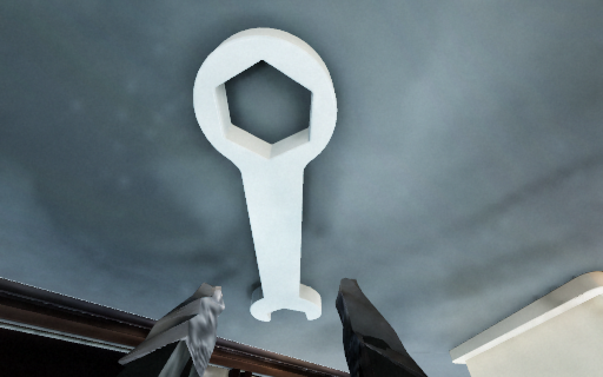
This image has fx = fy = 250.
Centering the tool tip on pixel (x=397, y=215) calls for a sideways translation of 50 millimetres to the right.
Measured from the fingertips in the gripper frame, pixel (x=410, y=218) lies 56 millimetres to the right, 23 millimetres up and 17 millimetres forward.
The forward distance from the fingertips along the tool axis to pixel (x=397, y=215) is 16 millimetres.
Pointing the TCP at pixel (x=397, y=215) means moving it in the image up.
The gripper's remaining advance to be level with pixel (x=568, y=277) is 26 millimetres.
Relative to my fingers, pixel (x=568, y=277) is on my right.
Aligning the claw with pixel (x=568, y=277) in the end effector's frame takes 158 millimetres to the right and 24 millimetres down.
